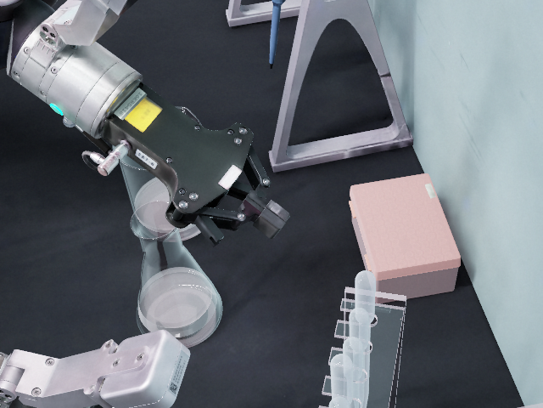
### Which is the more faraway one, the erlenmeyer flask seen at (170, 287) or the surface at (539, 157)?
As for the erlenmeyer flask seen at (170, 287) and the surface at (539, 157), the farther away is the erlenmeyer flask seen at (170, 287).

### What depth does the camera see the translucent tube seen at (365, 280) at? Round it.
The camera sees the translucent tube seen at (365, 280) at a depth of 0.57 m.

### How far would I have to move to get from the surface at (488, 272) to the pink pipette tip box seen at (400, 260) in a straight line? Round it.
The vector from the surface at (488, 272) to the pink pipette tip box seen at (400, 260) has a length of 0.08 m.

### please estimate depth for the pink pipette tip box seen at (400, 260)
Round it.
The depth of the pink pipette tip box seen at (400, 260) is 0.81 m.

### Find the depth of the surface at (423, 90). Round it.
The distance between the lens and the surface at (423, 90) is 0.89 m.

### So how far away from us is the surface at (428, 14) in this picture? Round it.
The distance from the camera to the surface at (428, 14) is 0.82 m.

